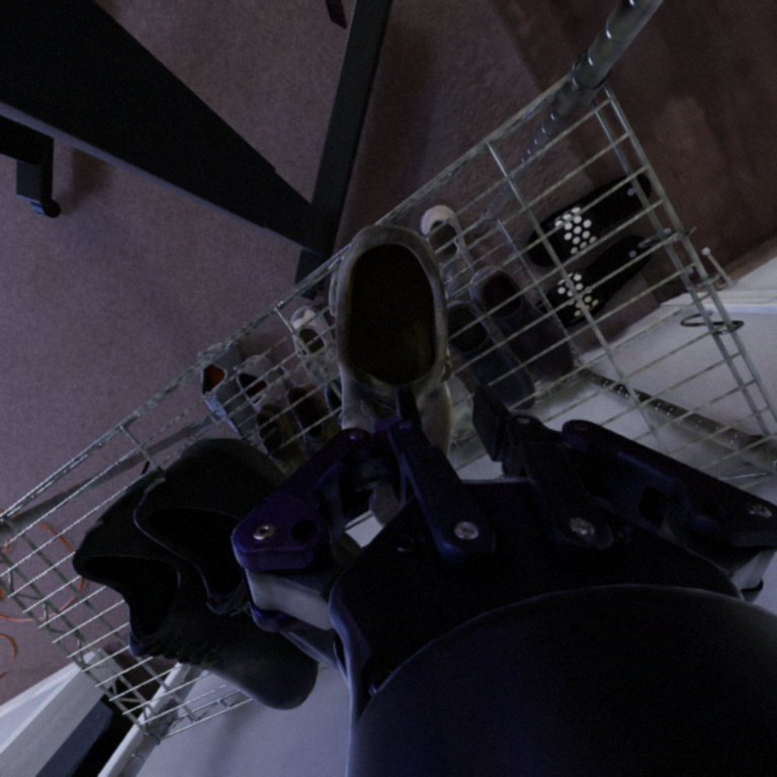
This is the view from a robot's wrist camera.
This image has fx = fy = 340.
Side of the shoe rack seen at (595, 71) with respect to the end effector: left or right?
Answer: Right
Check whether the point at (697, 305) lies right of the TCP. (yes/no)
Answer: Yes
In tool terms, how much left/right and up/down until the tool tip points at the point at (234, 618), in inches?
Answer: Left 7.4 inches / down 11.2 inches
